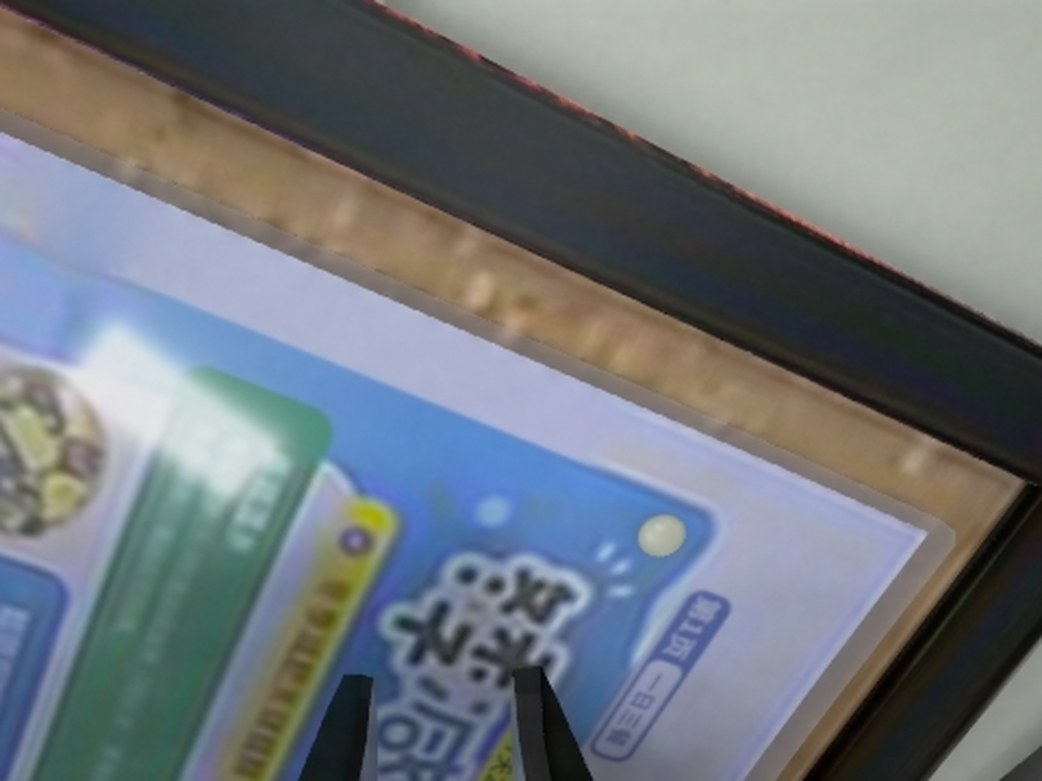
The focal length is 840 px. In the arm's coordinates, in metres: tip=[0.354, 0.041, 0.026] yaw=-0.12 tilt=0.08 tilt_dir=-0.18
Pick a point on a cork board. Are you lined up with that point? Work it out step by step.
Cork board: at (756, 337)
Going straight down, the gripper lands at: (431, 571)
Gap right in the picture ≈ 0.060 m
Gap up in the picture ≈ 0.050 m
Picture right, in the arm's axes = (cos(yaw), sin(yaw)) = (cos(-0.12), sin(-0.12)) = (0.993, -0.120)
Picture up, in the arm's axes = (-sin(yaw), cos(yaw)) = (0.120, 0.993)
Move = gap right * picture right + gap up * picture up = 0.060 * (0.993, -0.120) + 0.050 * (0.120, 0.993) = (0.066, 0.042) m
New position = tip + move = (0.354, 0.041) + (0.066, 0.042) = (0.420, 0.083) m
Distance to move = sqrt(0.066^2 + 0.042^2) = 0.078 m
Lined up (within 0.02 m)? 0.078 >= 0.02, so no
